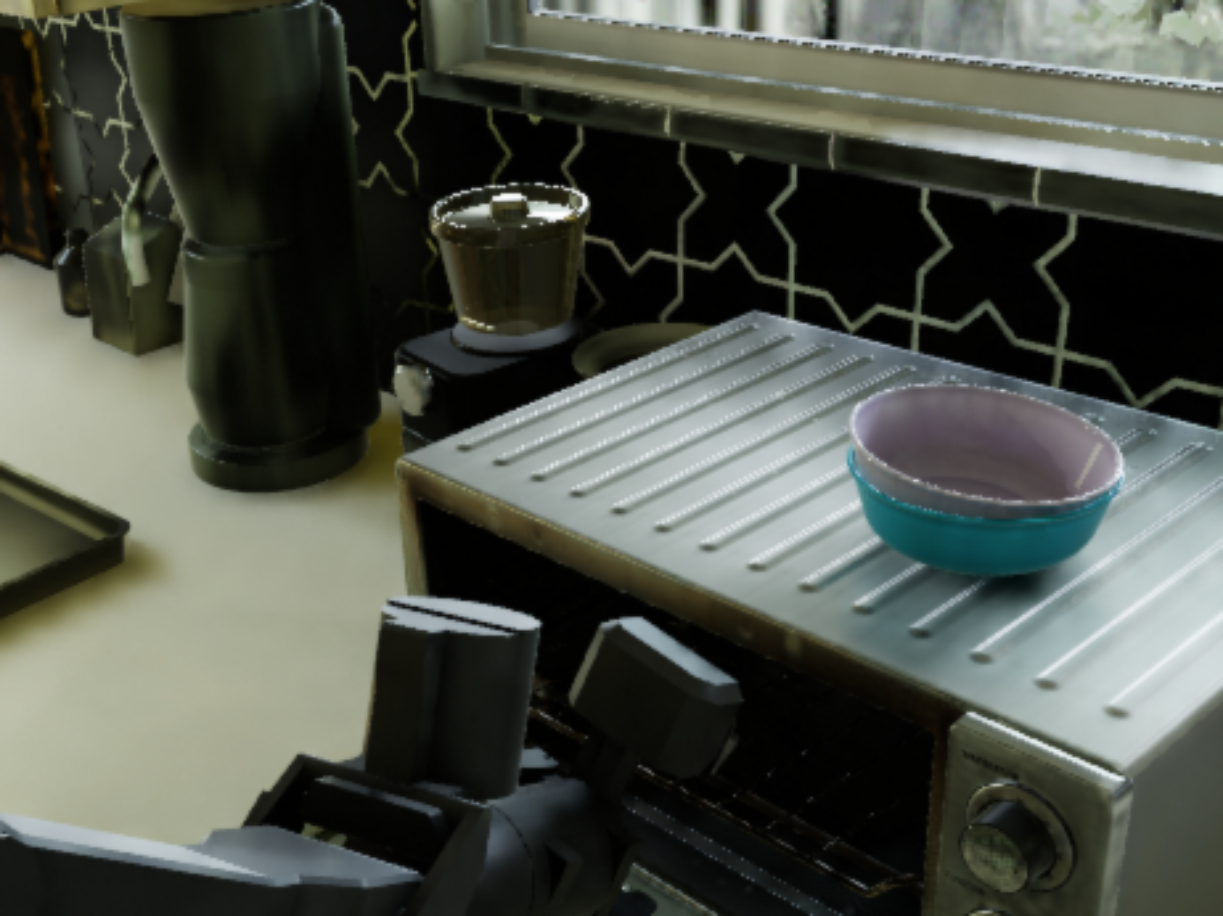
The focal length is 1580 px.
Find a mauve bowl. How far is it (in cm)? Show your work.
Pixel: (972, 459)
Edge pixels: (855, 451), (1119, 451)
Apparent size = 1119 - 855 = 264 px
Real size: about 11.9 cm
Depth = focal length * real size / apparent size = 1580 * 11.9 / 264 = 71.2 cm
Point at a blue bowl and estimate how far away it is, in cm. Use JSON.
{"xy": [1033, 554], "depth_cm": 66.5}
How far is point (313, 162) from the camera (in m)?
1.331
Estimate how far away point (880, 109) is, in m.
1.123
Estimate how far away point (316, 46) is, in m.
1.295
